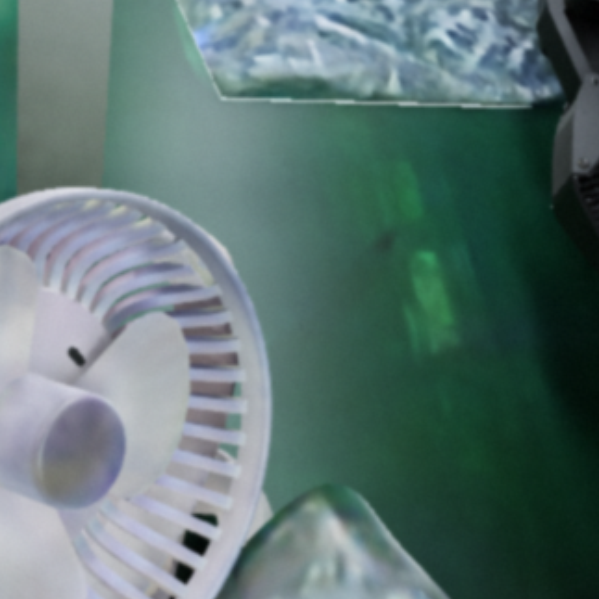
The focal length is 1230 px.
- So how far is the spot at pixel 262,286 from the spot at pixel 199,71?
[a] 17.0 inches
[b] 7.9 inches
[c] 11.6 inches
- b
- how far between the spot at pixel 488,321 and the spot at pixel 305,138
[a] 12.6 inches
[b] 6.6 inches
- b
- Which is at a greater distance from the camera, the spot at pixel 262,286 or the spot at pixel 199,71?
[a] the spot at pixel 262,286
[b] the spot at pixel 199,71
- b
